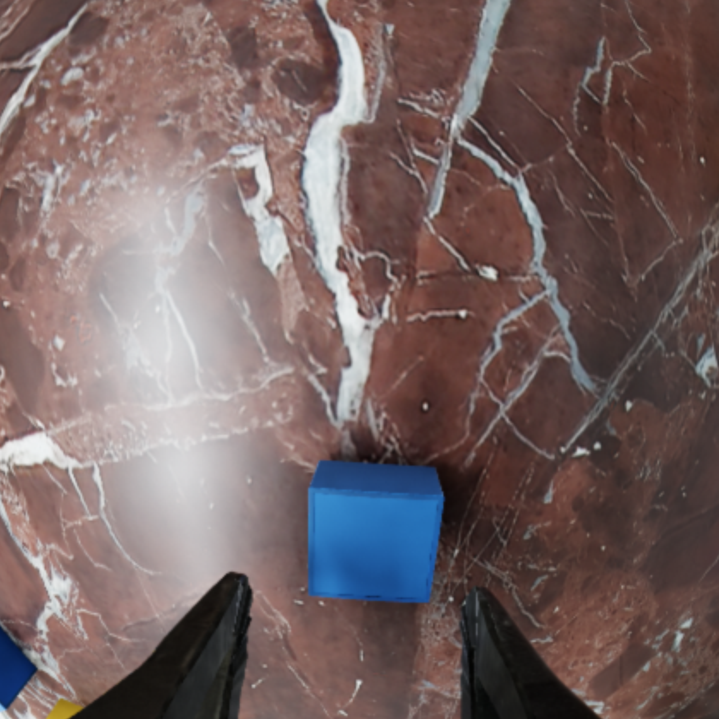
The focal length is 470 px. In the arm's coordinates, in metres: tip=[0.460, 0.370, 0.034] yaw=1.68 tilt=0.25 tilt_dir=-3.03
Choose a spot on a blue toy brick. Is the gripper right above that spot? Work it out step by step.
Blue toy brick: at (348, 504)
Where the gripper would land: (359, 575)
Error right in the picture ~ -0.003 m
Error up in the picture ~ 0.019 m
Picture right, in the arm's axes = (cos(yaw), sin(yaw)) = (cos(1.68), sin(1.68)) = (-0.109, 0.994)
Picture up, in the arm's axes = (-sin(yaw), cos(yaw)) = (-0.994, -0.109)
Move = error right * picture right + error up * picture up = -0.003 * (-0.109, 0.994) + 0.019 * (-0.994, -0.109) = (-0.019, -0.005) m
Goal = tip + move = (0.460, 0.370) + (-0.019, -0.005) = (0.441, 0.365) m
Length of the move = sqrt((-0.019)**2 + (-0.005)**2) = 0.01965 m
Lined up (within 0.02 m)? 0.01965 < 0.02, so yes
